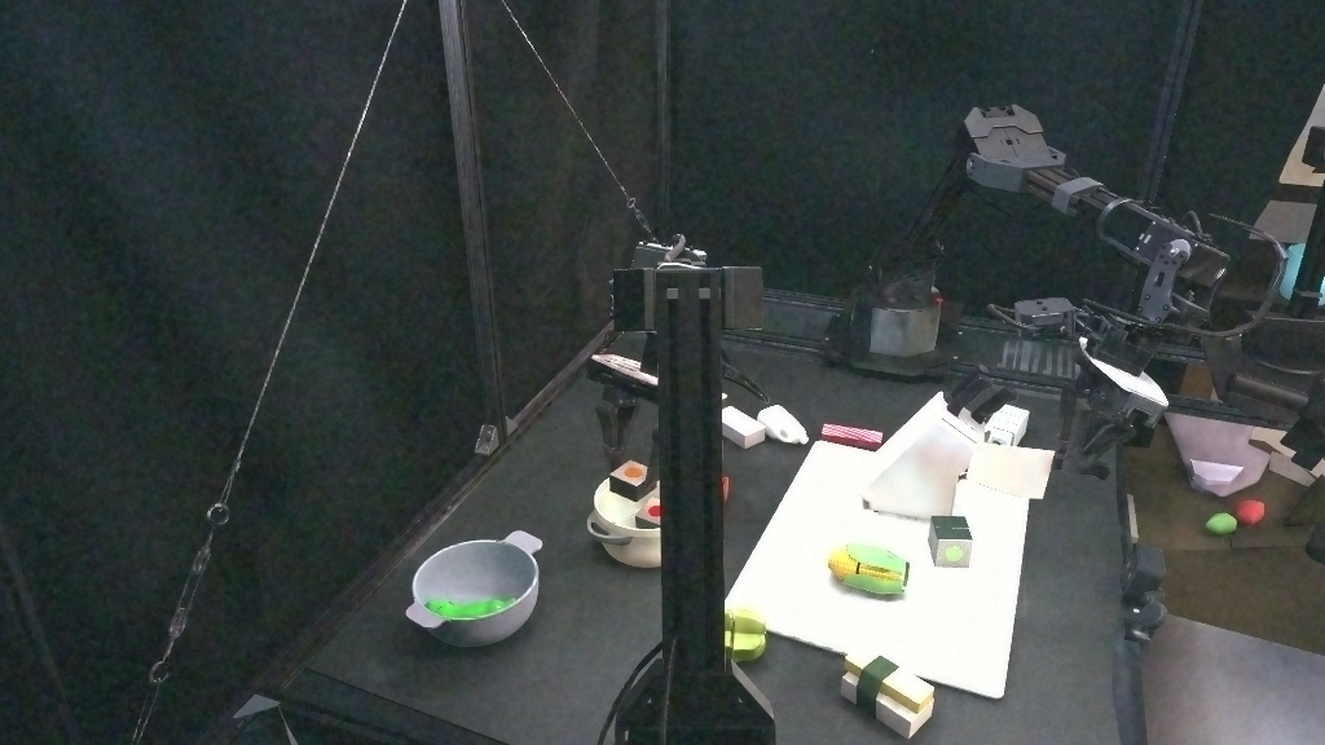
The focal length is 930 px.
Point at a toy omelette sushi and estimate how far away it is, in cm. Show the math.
Location: (901, 696)
Endpoints: (845, 665), (928, 718)
Span in the image = √((928 − 845)² + (718 − 665)²) = 98 px
Physical span ≈ 8.2 cm
Distance from the camera = focal length × physical span ÷ span in the image = 930 × 8.2 ÷ 98 = 77.8 cm
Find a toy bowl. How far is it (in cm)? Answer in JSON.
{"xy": [514, 561], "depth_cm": 95.4}
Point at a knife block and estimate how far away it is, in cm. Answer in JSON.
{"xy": [943, 448], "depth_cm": 100.5}
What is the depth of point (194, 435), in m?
0.735
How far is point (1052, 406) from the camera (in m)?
1.297
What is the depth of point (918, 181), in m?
1.516
